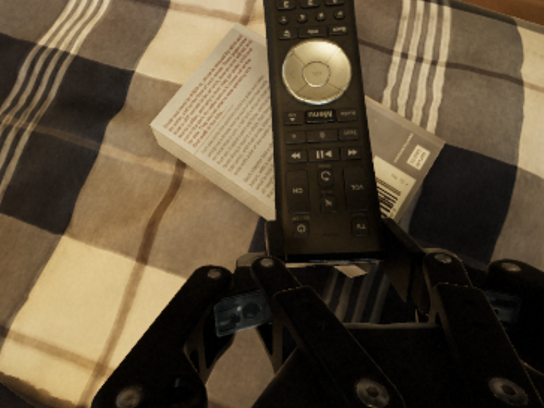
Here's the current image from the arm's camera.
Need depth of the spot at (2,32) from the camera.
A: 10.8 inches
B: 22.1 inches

A

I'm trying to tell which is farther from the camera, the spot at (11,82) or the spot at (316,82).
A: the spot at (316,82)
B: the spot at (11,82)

B

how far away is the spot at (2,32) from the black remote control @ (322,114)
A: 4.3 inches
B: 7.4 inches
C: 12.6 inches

C

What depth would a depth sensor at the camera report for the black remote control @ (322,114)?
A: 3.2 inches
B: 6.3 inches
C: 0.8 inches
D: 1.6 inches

B

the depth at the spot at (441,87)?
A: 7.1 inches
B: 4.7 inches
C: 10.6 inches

C

